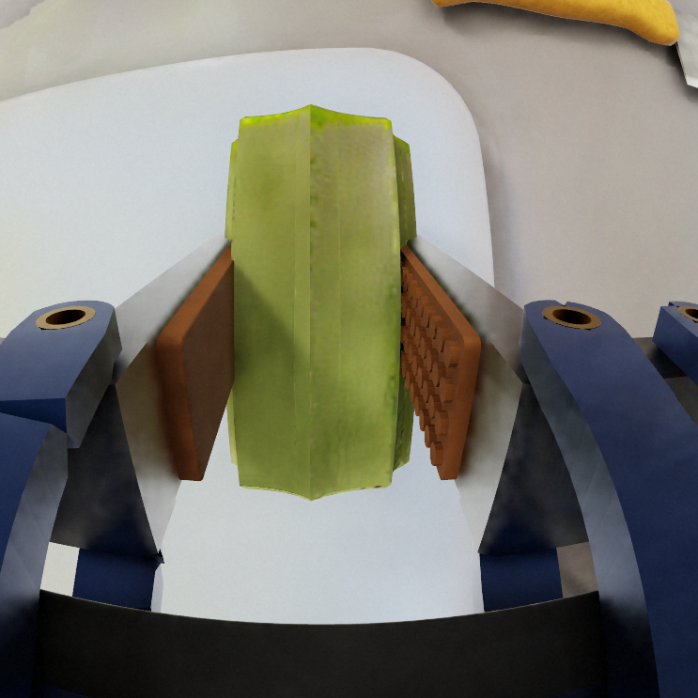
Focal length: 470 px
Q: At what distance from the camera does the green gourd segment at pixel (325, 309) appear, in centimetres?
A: About 7.8 centimetres.
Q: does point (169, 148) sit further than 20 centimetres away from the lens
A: no
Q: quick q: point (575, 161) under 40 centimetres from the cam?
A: yes
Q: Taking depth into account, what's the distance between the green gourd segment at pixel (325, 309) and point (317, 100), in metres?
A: Straight line: 0.086 metres.
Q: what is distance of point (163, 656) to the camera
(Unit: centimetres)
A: I'd say 1.6 centimetres.
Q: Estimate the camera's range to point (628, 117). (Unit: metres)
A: It's 0.168 metres away.
